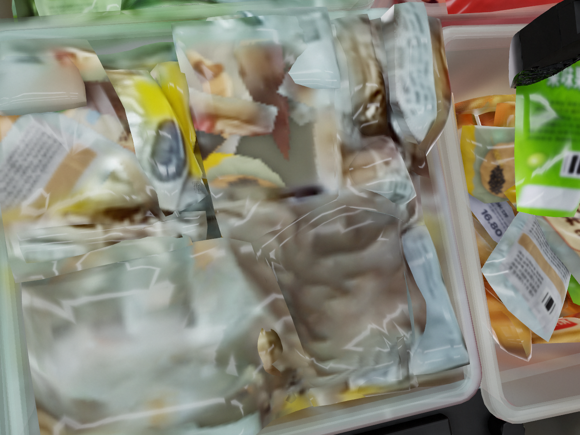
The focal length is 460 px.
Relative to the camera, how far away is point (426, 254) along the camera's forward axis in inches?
12.74

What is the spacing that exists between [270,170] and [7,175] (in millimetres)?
155

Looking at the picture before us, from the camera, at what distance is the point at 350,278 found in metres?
0.306

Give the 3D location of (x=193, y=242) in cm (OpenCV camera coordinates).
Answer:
(-6.1, 1.6, 29.0)

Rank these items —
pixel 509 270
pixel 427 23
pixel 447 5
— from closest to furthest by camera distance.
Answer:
pixel 427 23, pixel 447 5, pixel 509 270

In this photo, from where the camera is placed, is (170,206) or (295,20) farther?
(295,20)

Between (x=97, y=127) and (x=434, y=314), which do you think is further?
(x=434, y=314)

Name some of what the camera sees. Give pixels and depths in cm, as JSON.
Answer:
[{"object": "snack packaging", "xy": [283, 91], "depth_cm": 30.3}]

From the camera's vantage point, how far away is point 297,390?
0.309 meters

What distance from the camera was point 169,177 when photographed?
0.276m

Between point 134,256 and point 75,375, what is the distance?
0.081 meters

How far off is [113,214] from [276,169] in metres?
0.105

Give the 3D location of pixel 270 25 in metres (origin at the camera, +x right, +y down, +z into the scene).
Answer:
(-0.013, -0.128, 0.304)

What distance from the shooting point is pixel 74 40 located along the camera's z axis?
0.291 metres

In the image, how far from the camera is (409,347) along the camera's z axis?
31.1 centimetres

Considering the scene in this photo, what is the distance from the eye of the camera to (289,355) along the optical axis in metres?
0.294

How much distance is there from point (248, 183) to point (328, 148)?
58mm

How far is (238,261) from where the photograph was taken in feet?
0.960
